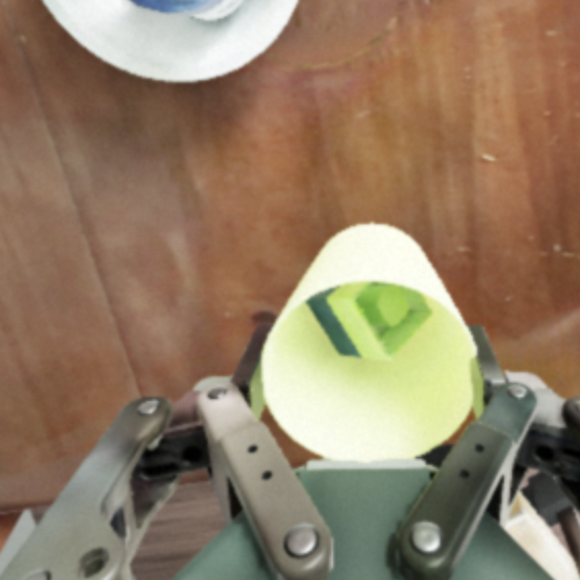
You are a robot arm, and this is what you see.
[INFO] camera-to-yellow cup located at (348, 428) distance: 203 millimetres.
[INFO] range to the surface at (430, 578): 99 millimetres.
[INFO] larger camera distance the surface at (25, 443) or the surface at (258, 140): The surface at (25, 443).
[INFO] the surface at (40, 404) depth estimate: 393 millimetres.
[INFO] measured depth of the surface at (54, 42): 277 millimetres.
